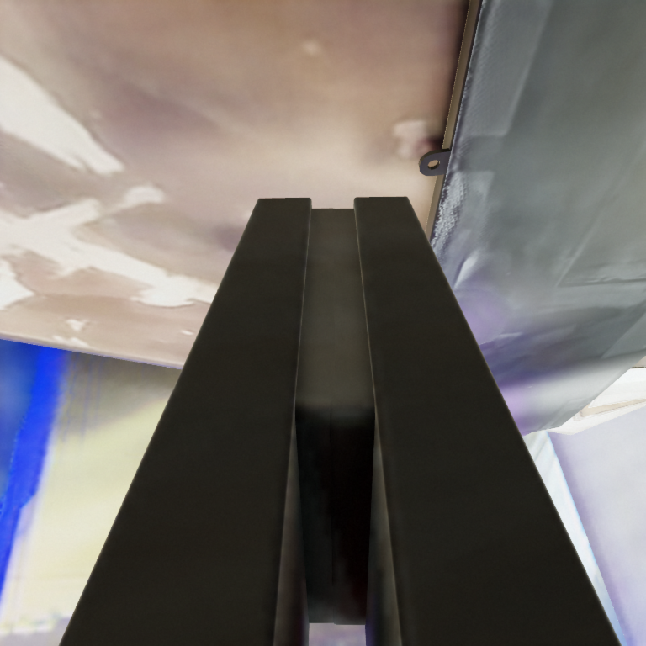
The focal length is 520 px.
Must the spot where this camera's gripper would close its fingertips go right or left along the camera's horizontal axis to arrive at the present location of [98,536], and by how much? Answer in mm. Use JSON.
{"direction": "left", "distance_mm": 92}

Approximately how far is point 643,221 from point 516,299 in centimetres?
4.1

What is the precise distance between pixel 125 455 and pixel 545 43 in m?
0.221

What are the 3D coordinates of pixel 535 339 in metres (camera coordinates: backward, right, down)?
(-0.193, 0.078, 0.006)

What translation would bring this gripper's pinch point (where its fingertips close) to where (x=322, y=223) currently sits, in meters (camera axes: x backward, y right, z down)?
(0.012, -0.001, -0.008)

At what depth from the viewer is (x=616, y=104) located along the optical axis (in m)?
0.105

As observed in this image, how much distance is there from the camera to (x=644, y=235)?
0.479ft

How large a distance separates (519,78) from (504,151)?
0.017m

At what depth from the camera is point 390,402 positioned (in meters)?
0.032

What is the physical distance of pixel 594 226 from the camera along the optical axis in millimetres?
139

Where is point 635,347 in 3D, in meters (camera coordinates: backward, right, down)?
(-0.212, 0.127, 0.010)

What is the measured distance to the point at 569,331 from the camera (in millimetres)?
191

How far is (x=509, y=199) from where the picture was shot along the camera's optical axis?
12.5 centimetres

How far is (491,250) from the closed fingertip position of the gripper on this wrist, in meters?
0.085

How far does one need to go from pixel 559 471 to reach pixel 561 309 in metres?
0.210

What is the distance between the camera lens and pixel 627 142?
0.376 ft

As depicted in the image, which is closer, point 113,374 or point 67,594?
point 67,594

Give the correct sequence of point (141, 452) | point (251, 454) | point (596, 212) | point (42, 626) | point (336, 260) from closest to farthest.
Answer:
point (251, 454) < point (336, 260) < point (596, 212) < point (42, 626) < point (141, 452)

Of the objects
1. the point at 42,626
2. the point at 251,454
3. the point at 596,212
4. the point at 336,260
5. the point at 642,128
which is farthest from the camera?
the point at 42,626

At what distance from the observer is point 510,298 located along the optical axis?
165mm

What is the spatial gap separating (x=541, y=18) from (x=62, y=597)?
0.751 feet

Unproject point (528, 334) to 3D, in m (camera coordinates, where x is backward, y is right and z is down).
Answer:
(-0.189, 0.074, 0.004)

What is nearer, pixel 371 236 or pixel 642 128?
pixel 371 236

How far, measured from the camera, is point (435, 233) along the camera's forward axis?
0.132m

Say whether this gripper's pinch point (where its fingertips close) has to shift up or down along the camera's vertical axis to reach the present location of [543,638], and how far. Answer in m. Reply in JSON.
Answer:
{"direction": "down", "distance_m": 0.016}

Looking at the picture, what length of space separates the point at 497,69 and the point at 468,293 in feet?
0.246

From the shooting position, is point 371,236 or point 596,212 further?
point 596,212
